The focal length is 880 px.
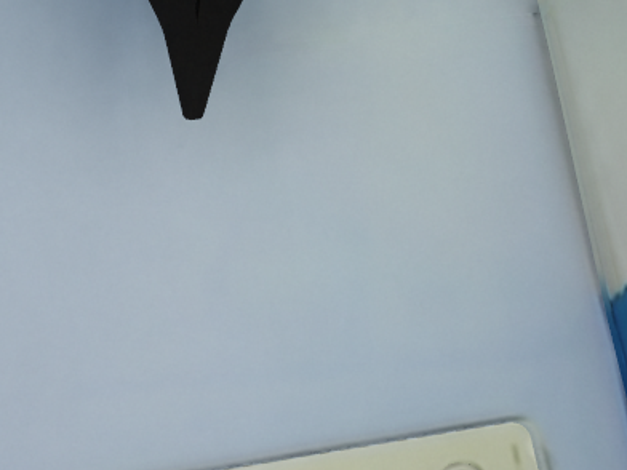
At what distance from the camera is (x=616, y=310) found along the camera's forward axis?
39.7cm

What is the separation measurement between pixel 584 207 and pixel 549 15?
89mm

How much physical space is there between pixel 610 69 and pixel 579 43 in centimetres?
2.6

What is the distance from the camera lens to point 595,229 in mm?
404

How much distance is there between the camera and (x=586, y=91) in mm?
379

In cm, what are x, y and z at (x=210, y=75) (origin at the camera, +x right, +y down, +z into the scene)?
(-2.6, -4.0, 21.7)

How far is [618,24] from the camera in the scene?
351 millimetres

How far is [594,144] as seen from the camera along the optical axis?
38.2 cm

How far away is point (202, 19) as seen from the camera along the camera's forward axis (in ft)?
0.66

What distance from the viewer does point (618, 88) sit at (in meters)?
0.35

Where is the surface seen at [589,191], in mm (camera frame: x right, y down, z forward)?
(119, -20, 404)

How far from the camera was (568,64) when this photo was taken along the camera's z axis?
396 mm

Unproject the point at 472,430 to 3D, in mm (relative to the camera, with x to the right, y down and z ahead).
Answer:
(62, 77, 365)

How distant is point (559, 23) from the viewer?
398mm
